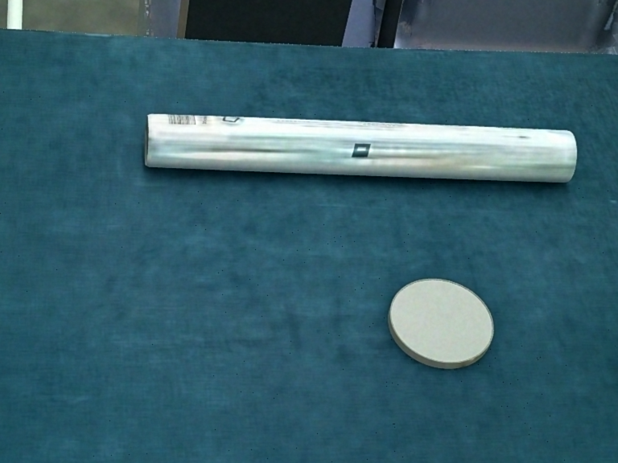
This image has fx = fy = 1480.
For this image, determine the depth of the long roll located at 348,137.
1.027 meters
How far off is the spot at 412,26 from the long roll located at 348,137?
0.370 meters
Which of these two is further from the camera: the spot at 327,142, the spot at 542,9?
the spot at 542,9
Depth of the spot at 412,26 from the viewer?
1.368 meters
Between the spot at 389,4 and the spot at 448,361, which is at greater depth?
the spot at 389,4
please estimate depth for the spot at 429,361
0.949 meters
